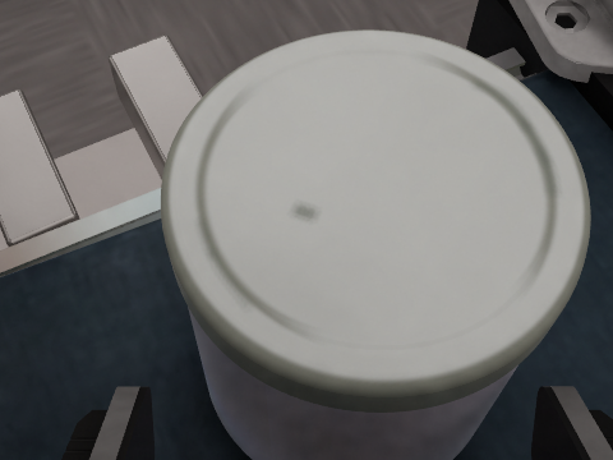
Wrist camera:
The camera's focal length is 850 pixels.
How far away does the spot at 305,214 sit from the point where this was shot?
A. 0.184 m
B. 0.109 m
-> A
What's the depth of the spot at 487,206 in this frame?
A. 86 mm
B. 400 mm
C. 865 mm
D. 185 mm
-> D
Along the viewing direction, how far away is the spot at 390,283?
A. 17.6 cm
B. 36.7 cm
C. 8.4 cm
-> A
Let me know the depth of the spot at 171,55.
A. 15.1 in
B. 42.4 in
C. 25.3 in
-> A
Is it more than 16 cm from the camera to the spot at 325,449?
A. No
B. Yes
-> B
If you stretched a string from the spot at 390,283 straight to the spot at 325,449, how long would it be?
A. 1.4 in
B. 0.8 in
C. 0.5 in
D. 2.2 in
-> D
